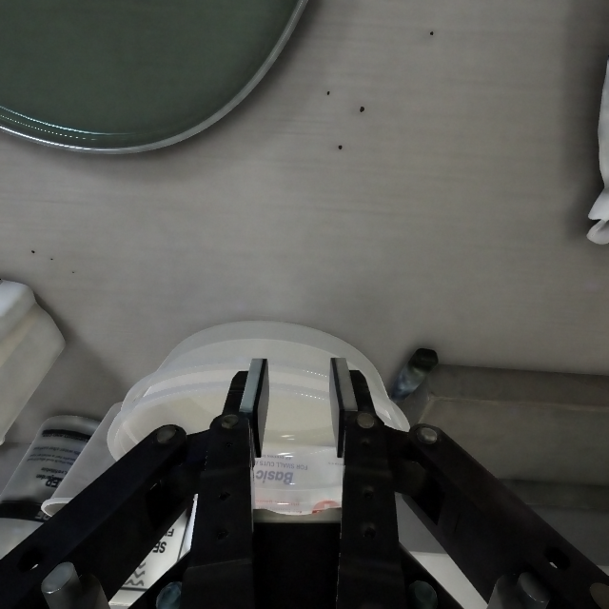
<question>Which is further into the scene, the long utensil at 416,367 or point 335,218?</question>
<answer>the long utensil at 416,367</answer>
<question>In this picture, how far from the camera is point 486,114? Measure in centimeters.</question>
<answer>17.4 cm</answer>
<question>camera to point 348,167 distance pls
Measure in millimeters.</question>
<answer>197 mm</answer>
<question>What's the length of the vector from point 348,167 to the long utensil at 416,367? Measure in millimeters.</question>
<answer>185 mm</answer>
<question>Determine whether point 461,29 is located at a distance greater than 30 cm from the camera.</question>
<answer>no</answer>
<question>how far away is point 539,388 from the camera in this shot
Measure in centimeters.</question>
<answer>30.8 cm</answer>
